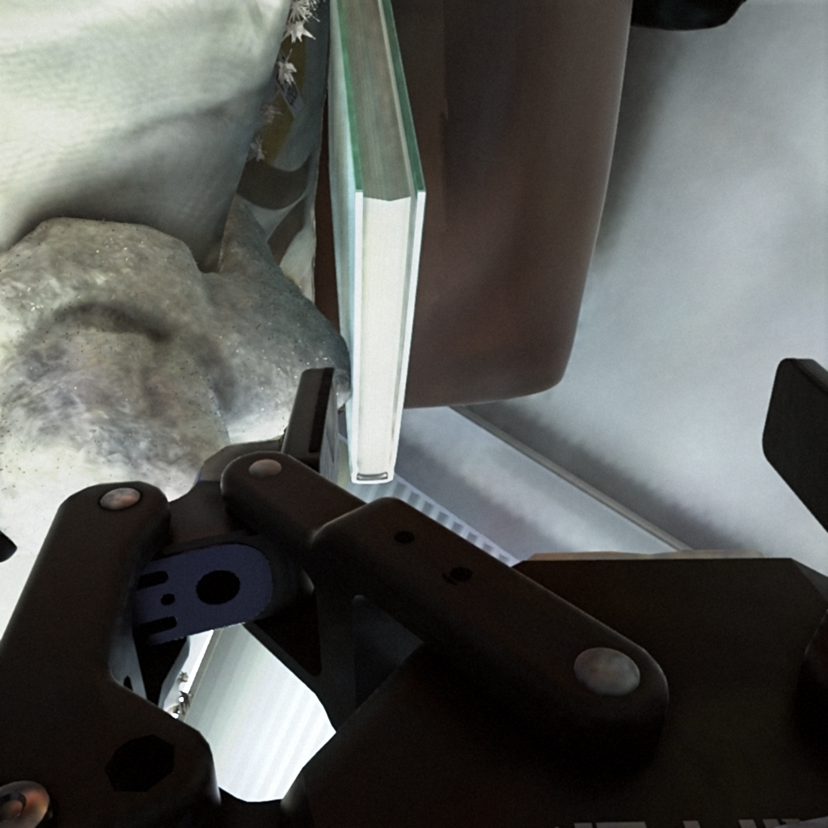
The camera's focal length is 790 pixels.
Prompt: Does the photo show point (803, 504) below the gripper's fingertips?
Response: yes

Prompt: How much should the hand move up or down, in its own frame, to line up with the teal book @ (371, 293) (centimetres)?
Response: 1.8 centimetres down

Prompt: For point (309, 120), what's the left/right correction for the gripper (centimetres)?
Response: 7.6 centimetres to the left

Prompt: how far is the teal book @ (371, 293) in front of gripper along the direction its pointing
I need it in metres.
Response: 0.111 metres

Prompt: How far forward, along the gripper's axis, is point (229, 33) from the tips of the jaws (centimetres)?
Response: 12.8 centimetres

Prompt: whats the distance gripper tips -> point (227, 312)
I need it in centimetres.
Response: 14.6 centimetres

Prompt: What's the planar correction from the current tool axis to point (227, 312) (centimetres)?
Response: 9.1 centimetres to the left and 2.5 centimetres down

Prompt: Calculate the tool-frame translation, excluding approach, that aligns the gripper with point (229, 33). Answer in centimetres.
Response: 8.4 centimetres to the left and 6.3 centimetres up

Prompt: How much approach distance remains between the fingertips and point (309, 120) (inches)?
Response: 11.2 inches

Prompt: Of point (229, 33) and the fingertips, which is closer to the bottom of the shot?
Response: the fingertips

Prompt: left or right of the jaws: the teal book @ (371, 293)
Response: left

